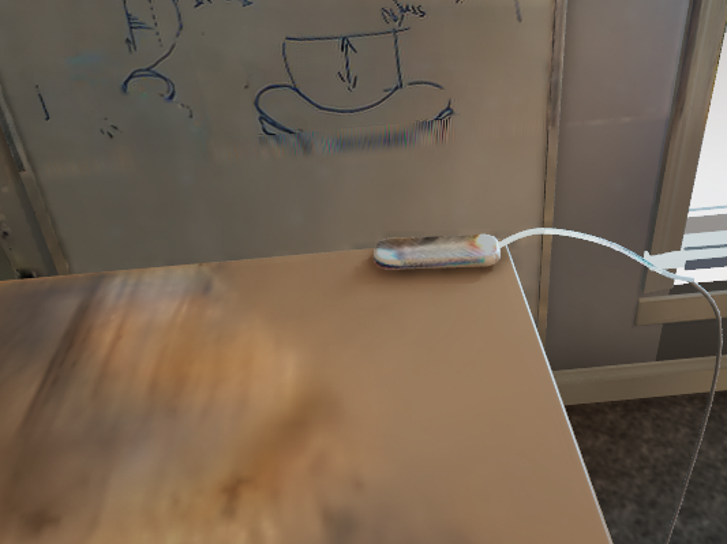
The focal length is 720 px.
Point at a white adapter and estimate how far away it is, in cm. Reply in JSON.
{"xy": [478, 251], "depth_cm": 39.3}
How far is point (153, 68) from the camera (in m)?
1.017
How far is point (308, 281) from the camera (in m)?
0.393
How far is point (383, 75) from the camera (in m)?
1.043
